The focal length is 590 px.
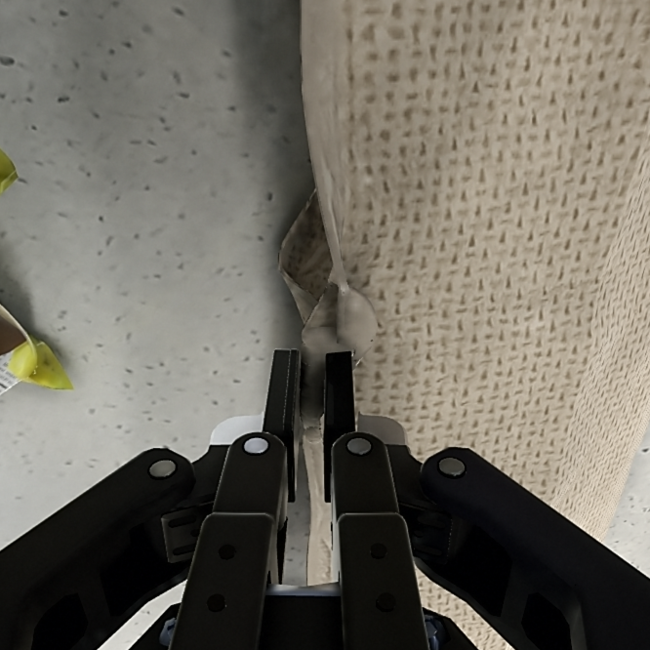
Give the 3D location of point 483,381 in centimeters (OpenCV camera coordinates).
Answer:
(4.7, 1.7, 17.5)

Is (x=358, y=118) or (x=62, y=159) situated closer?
(x=358, y=118)

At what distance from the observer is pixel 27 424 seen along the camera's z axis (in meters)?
0.267

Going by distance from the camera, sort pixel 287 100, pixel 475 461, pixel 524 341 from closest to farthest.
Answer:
pixel 475 461
pixel 524 341
pixel 287 100

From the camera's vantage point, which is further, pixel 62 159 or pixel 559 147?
pixel 62 159

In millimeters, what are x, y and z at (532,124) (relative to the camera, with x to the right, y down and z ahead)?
(50, -49, 142)

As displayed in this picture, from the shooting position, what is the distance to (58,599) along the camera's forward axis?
0.100 m

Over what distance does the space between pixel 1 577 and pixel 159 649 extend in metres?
0.029

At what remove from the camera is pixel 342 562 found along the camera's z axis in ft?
0.311

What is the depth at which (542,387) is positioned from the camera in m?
0.179

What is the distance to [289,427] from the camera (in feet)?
0.432

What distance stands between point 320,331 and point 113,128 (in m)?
0.106

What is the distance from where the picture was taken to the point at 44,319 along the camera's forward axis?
0.783 ft

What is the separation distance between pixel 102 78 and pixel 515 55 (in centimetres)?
13.1

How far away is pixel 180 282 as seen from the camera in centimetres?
23.0

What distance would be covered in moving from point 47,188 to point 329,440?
0.485 feet

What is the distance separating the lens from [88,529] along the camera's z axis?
0.342ft

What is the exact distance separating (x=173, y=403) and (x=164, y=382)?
12 mm

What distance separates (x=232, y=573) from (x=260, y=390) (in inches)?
6.52

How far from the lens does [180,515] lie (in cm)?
11.7

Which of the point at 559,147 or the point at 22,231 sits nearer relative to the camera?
the point at 559,147

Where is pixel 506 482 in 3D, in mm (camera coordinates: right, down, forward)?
(35, 30, 114)

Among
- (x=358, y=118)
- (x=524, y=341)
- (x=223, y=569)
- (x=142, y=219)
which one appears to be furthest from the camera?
(x=142, y=219)
